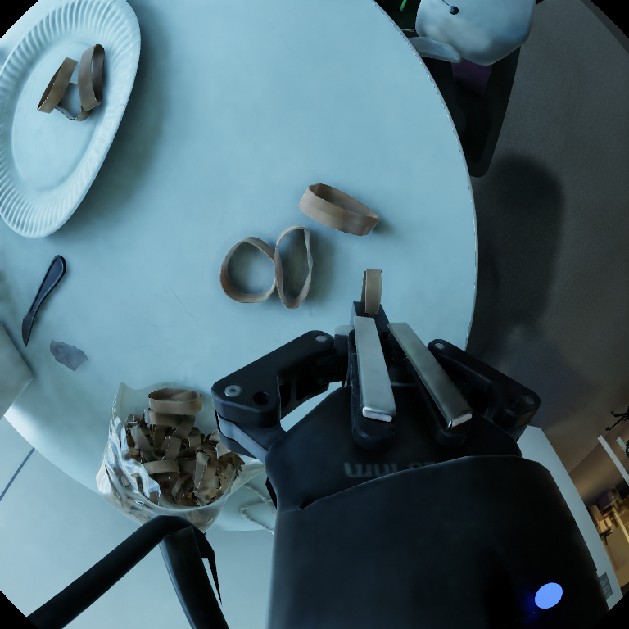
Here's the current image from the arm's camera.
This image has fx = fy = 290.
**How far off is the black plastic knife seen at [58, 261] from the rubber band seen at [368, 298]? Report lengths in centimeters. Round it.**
27

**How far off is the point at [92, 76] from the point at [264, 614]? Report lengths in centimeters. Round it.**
106

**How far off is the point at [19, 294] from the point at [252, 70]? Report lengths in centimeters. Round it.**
34

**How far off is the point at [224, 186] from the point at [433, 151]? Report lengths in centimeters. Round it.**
14

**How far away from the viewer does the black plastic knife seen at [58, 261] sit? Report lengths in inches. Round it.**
7

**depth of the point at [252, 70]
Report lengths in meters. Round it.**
0.13

